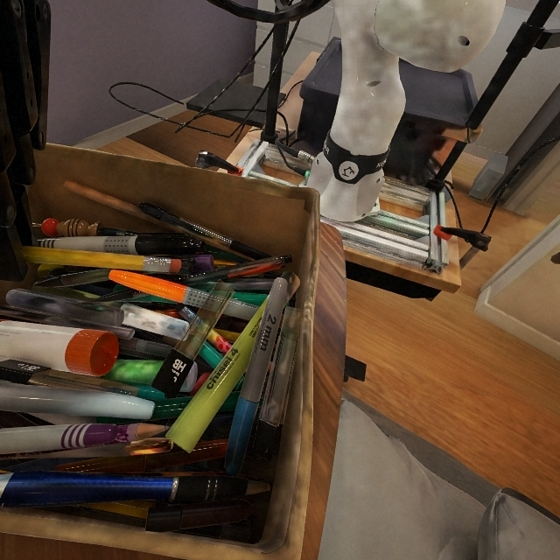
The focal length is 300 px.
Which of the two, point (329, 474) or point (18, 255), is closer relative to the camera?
point (18, 255)

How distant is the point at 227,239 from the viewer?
0.246 metres

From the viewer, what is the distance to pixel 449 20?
341mm

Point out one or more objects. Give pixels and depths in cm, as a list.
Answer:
- yellow pencil (116, 260): 15.4 cm
- glue stick (44, 339): 18.3 cm
- highlighter (209, 395): 17.2 cm
- ballpoint pen (36, 490): 13.2 cm

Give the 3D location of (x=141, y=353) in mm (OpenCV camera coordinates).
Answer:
(-94, 50, 206)

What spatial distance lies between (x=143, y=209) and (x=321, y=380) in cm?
19.1

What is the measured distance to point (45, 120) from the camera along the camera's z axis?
13.4cm

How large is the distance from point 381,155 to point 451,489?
0.598 metres

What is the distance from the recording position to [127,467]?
16.0cm

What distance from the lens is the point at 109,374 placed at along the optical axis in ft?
0.635

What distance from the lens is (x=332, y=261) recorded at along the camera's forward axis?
0.326m

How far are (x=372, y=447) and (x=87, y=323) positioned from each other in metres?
0.478

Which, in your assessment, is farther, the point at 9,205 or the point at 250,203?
the point at 250,203

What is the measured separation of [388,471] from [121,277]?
49.6 centimetres

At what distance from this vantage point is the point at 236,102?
96.5 cm

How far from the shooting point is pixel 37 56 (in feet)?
0.396

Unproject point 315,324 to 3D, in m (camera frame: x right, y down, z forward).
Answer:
(0.032, 0.040, 0.273)

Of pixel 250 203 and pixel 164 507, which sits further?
pixel 250 203
